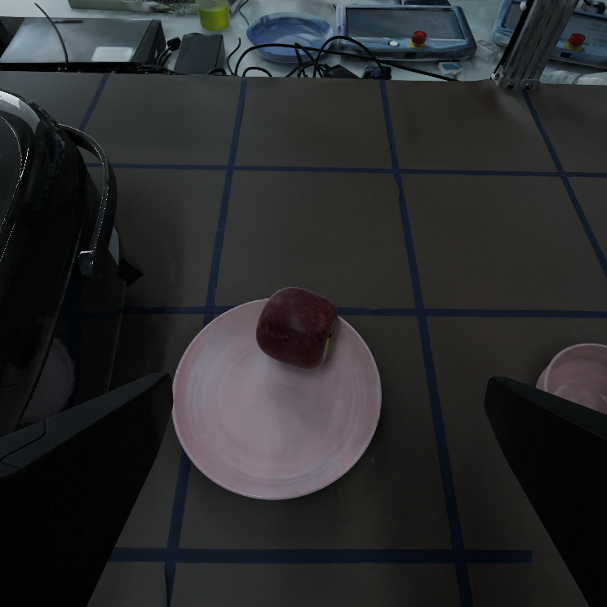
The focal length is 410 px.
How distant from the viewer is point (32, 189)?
273 millimetres

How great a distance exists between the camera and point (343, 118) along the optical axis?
65.7 centimetres

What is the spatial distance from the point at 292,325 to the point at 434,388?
6.67 inches

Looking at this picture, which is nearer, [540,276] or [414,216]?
[540,276]

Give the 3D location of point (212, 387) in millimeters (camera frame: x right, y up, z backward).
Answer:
(-91, -85, -406)

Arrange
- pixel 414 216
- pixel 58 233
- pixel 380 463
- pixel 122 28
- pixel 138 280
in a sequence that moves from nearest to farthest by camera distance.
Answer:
pixel 58 233 → pixel 380 463 → pixel 138 280 → pixel 414 216 → pixel 122 28

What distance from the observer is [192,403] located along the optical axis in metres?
0.39

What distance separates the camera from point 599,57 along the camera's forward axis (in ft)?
2.86

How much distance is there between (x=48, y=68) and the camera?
78.2 cm

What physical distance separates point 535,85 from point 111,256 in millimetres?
743

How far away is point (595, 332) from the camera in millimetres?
455

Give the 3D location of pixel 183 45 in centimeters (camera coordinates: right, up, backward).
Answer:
(-24.8, 53.7, -85.1)

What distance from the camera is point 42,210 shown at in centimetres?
27.7

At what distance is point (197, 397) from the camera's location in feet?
1.30

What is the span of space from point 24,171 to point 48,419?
0.879ft

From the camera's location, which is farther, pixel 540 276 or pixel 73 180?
pixel 540 276

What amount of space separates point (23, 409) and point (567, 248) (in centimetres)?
59.3
